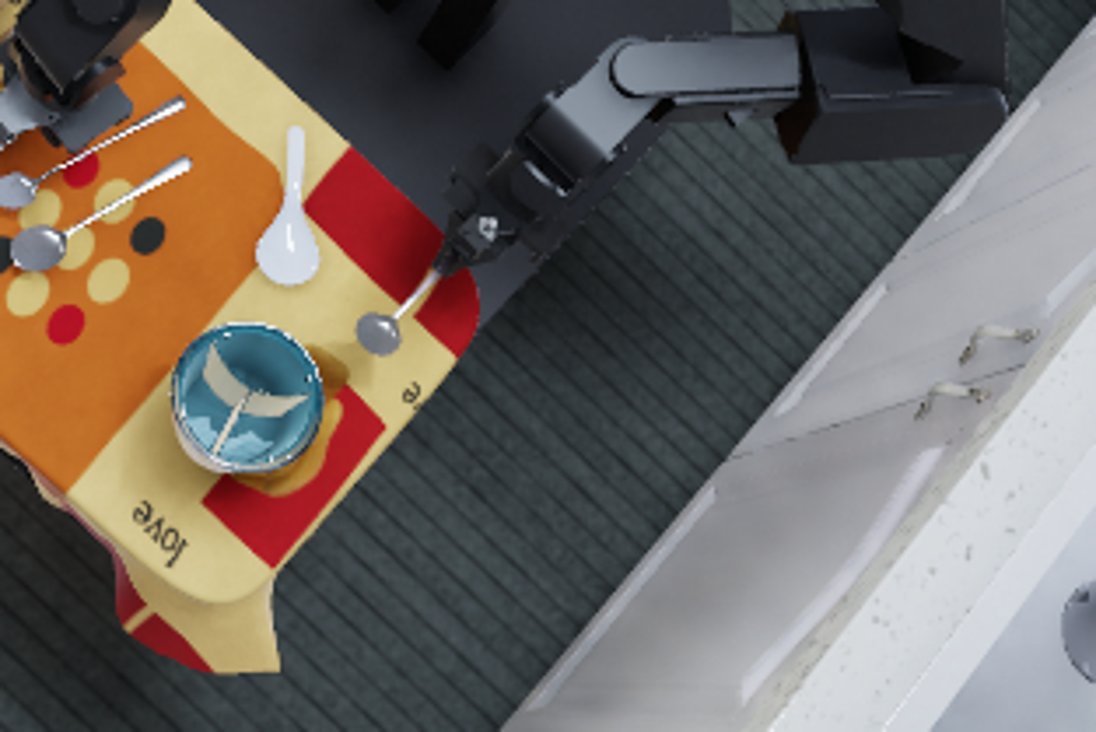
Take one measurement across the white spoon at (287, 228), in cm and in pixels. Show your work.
Physical span ~ 14.3 cm
Opposite edges: (287, 130), (287, 283)
Span in the image = 283 - 130 = 153 px
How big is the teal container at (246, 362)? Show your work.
Physical span ~ 12.5 cm
Opposite edges: (172, 397), (325, 397)
Span in the image = 325 - 172 = 153 px
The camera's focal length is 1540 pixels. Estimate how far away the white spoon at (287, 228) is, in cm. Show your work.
Distance = focal length * physical span / span in the image = 1540 * 14.3 / 153 = 143.9 cm
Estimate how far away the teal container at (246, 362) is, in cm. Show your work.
Distance = focal length * physical span / span in the image = 1540 * 12.5 / 153 = 125.8 cm
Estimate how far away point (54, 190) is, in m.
1.362
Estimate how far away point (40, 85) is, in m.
1.162
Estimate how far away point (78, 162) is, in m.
1.371
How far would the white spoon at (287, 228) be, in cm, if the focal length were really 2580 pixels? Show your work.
Distance = focal length * physical span / span in the image = 2580 * 14.3 / 153 = 241.1 cm
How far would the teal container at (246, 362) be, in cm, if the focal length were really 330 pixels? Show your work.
Distance = focal length * physical span / span in the image = 330 * 12.5 / 153 = 27.0 cm
